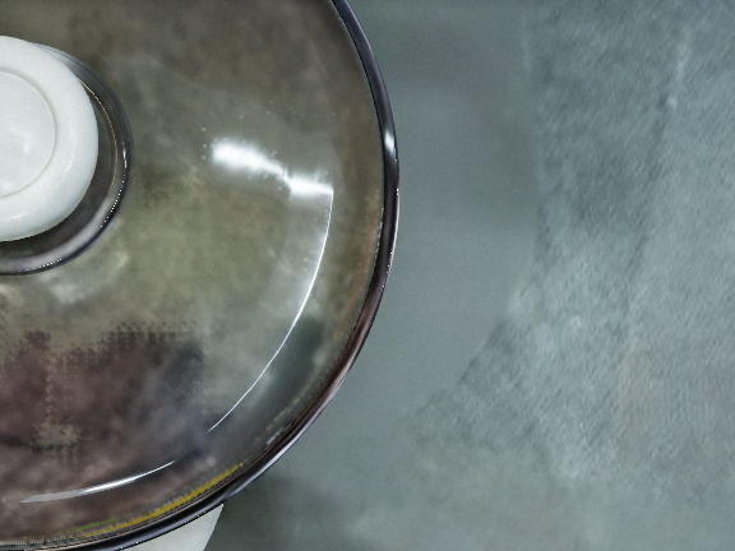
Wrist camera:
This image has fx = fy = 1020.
Query: Straight-line distance, pixel x=179, y=86 to pixel x=266, y=88? Measure in cm. Leave out the unit.
Result: 1.3
Query: what is distance of pixel x=435, y=304 to the camera
Measure in cm. Leave out the unit.
Result: 22.0
Query: Tell me the distance from the camera to pixel x=675, y=477. Measure in cm. Leave out the unit.
Result: 22.2
Query: Need the farther of pixel x=363, y=528 and pixel x=266, y=88 from the camera.
Result: pixel x=363, y=528
Query: What's the z-distance of pixel x=528, y=22 from the camera? Measure in cm. Leave out the unit.
Result: 23.1
Query: What's the distance from my viewpoint to pixel x=179, y=86? Measure in cm. Leave out the unit.
Result: 14.7
